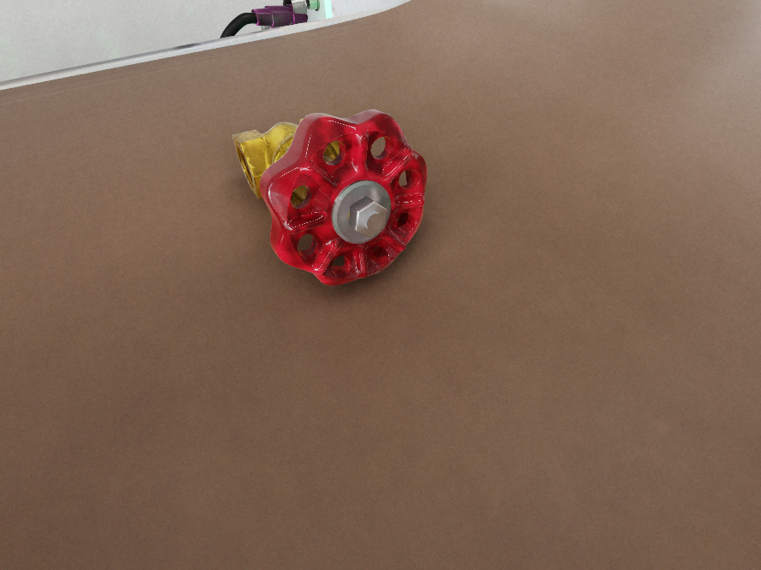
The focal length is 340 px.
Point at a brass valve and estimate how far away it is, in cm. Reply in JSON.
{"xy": [328, 182], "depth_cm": 8.9}
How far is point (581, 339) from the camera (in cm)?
11.2
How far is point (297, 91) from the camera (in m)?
0.203
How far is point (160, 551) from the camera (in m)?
0.076
